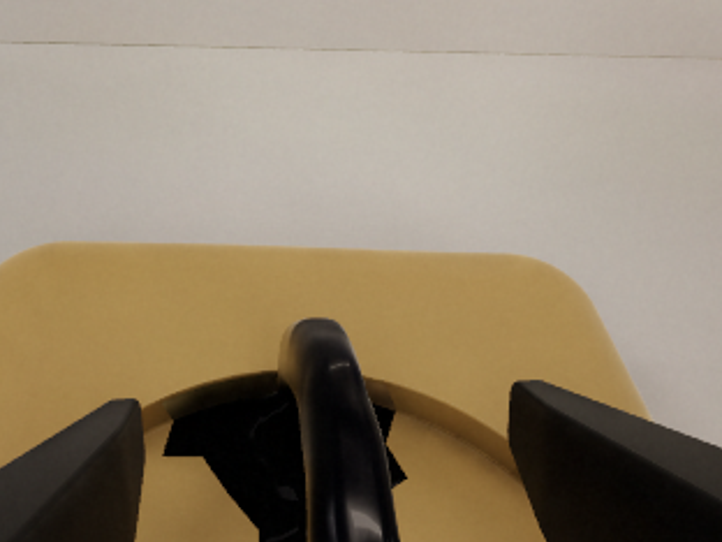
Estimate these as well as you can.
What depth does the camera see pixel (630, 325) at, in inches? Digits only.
10.3

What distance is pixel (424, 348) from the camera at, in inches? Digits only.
7.0

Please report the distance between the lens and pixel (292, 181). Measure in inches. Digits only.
11.8

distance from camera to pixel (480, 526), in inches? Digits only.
6.2

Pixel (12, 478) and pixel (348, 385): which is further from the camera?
pixel (348, 385)

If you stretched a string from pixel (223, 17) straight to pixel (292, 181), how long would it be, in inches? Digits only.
6.3

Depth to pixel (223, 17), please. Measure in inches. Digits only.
16.1

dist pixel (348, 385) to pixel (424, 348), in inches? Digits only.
3.1

